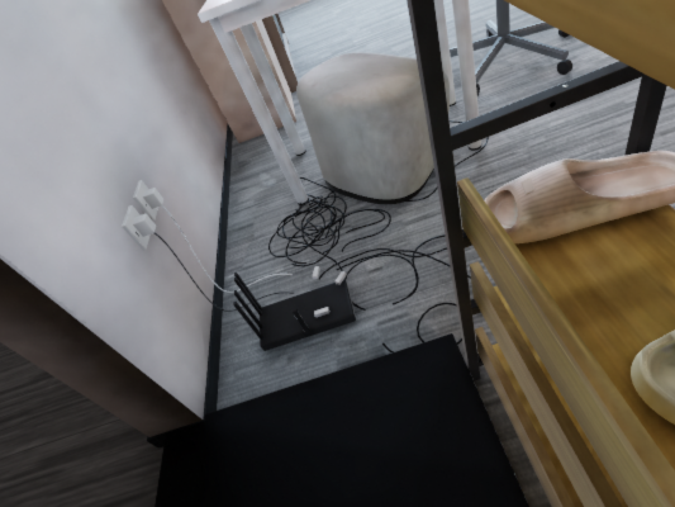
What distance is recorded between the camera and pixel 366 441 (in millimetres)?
900

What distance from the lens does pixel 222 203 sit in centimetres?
176.6

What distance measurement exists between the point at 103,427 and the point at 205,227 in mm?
695

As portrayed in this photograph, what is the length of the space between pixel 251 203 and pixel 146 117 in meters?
0.555

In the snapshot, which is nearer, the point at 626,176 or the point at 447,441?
the point at 626,176

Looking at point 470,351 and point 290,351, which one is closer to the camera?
point 470,351

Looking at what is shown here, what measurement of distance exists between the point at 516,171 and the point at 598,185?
88.3cm

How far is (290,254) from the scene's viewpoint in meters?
1.483

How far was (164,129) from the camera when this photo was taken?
1.447 m

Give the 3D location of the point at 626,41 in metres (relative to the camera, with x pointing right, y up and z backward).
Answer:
(0.128, 0.094, -0.184)

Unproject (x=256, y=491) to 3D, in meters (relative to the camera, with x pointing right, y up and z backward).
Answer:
(-0.173, -0.508, -0.900)

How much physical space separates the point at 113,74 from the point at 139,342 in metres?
0.807

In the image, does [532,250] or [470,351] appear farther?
[470,351]

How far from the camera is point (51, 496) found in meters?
1.105

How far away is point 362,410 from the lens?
95.2 centimetres

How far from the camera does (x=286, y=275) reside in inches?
55.60

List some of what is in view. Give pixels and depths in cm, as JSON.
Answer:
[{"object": "router", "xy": [334, 313], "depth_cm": 119.3}, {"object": "desk chair", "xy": [499, 34], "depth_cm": 186.9}, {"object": "beige slipper", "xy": [592, 189], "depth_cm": 58.8}]

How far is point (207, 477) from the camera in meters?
0.956
